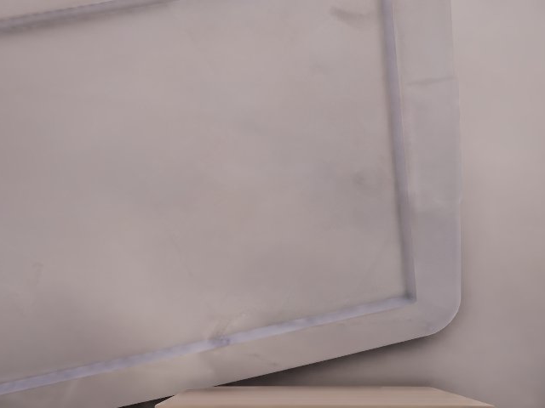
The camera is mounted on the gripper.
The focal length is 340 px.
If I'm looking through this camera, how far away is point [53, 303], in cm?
16.1 centimeters.
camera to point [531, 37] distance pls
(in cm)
27.9 centimeters.
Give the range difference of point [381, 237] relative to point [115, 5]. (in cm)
4.1 centimeters.
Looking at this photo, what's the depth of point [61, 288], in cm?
16.0 centimeters.
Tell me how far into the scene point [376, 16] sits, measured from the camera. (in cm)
14.5 centimeters.
